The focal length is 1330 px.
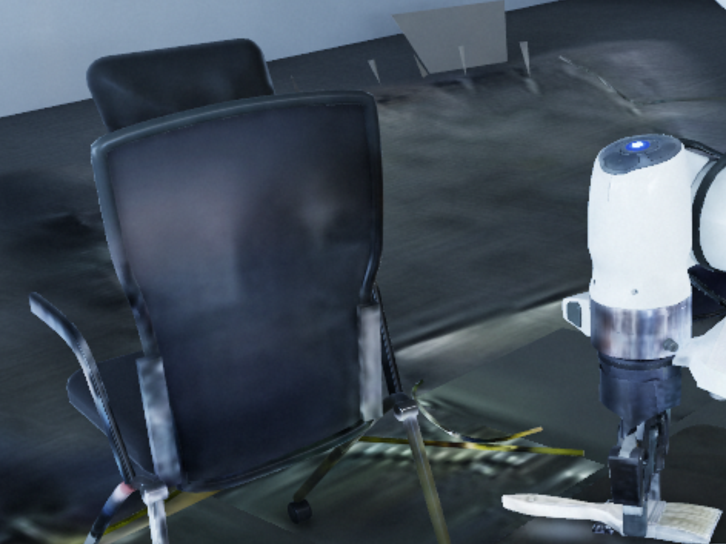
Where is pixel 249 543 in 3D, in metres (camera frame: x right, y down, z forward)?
(-0.227, 0.546, 2.670)

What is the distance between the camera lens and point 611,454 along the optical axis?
112.1cm

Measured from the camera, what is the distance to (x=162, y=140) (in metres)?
1.859

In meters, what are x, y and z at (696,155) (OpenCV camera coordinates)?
(0.287, -0.101, 1.134)

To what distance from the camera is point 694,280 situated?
1.283 m

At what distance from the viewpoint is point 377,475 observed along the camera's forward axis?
114.21 inches

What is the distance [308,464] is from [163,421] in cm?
104.8

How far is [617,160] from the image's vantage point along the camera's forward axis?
108.1 cm

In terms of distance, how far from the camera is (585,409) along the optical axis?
3.126m

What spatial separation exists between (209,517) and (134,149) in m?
1.168

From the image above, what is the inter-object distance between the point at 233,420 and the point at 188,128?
1.539ft

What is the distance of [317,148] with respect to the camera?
78.25 inches

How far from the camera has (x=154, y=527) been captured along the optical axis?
1.974 metres
